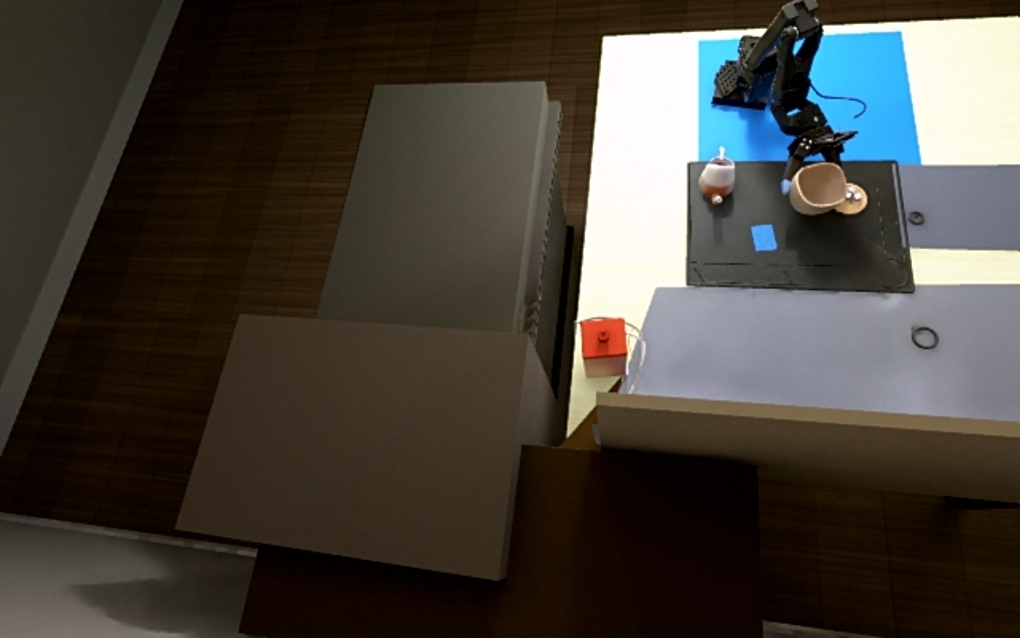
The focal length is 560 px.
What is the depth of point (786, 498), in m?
1.509
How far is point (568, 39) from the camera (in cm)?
218.5
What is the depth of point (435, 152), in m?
1.031
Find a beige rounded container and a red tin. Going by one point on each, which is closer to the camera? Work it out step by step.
Beige rounded container: pixel (813, 189), depth ≈ 96.3 cm
Red tin: pixel (604, 340), depth ≈ 83.7 cm
Comparison: 83.7 < 96.3
Closer to the camera: red tin
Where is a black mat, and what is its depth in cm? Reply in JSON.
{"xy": [796, 243], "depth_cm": 97.9}
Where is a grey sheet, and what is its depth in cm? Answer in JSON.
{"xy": [992, 204], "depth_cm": 94.8}
